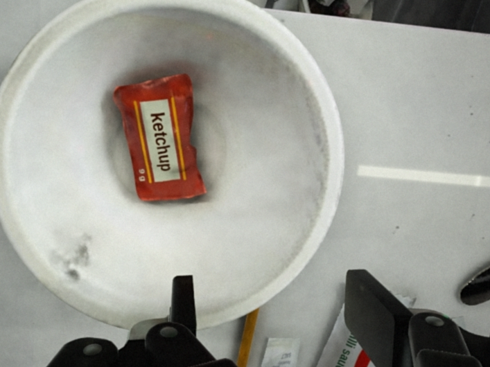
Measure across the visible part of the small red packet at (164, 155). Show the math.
Real size ≈ 6.7 cm
Endpoints: (150, 80), (173, 199)
Size in pixels = √((173 - 150)² + (199 - 80)²) = 121 px
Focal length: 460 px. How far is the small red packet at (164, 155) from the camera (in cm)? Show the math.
Depth = focal length · real size / size in pixels = 460 · 6.7 / 121 = 25.5 cm
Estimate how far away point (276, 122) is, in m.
0.226
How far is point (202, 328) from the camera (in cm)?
21.7
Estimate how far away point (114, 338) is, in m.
0.288
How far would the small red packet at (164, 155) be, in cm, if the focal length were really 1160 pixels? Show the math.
Depth = focal length · real size / size in pixels = 1160 · 6.7 / 121 = 64.2 cm
